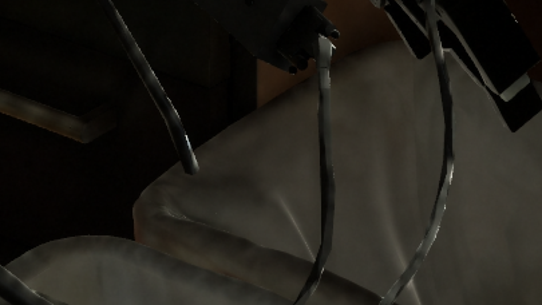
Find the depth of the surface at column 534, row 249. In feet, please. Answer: About 6 feet
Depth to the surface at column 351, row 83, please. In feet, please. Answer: About 6 feet
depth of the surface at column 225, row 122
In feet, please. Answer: About 6 feet
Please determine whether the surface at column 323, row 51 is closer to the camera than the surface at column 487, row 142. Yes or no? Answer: Yes
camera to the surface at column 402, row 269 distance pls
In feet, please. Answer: About 6 feet
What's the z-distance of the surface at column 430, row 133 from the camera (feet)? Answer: About 6 feet
